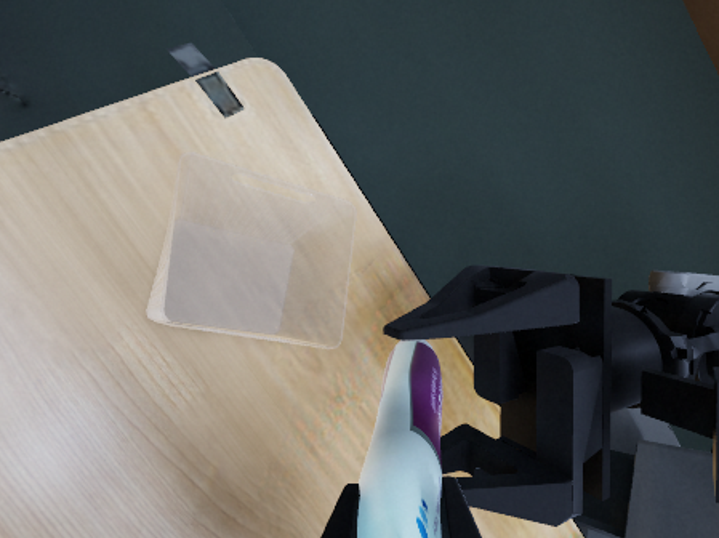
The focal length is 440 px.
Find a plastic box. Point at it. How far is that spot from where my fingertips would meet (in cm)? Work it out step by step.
Where the fingertips would meet: pixel (400, 494), depth ≈ 10.7 cm
Plastic box: pixel (289, 282), depth ≈ 37.2 cm
Forward = object depth − fingertip depth = 37.2 − 10.7 = 26.5 cm
Right of the fingertips ≈ -9.8 cm
Down from the fingertips ≈ -2.3 cm
Distance = √(forward² + right² + down²) = √(26.5² + (-9.8)² + (-2.3)²) = 28.3 cm
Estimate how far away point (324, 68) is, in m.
1.15
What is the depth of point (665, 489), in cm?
63.9
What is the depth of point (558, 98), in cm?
170.5
